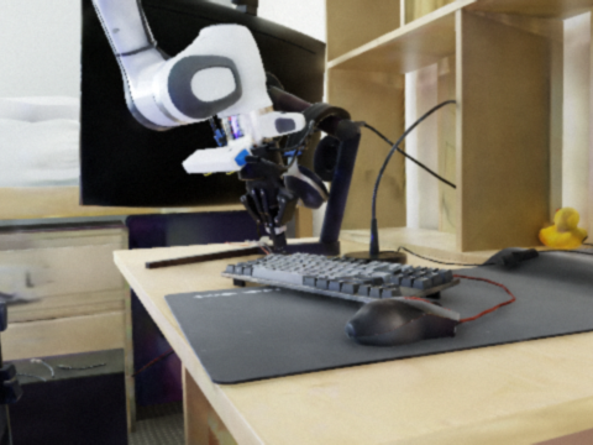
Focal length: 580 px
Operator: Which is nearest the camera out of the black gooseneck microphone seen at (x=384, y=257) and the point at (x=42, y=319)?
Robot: The black gooseneck microphone seen at (x=384, y=257)
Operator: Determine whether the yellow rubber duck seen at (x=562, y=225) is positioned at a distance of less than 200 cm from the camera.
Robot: Yes
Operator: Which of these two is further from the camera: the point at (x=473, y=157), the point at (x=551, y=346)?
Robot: The point at (x=473, y=157)
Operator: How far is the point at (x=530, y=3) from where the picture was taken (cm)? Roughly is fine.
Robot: Approx. 104 cm
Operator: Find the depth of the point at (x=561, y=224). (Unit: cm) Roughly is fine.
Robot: Approx. 111 cm
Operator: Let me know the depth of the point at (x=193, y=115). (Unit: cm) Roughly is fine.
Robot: Approx. 83 cm
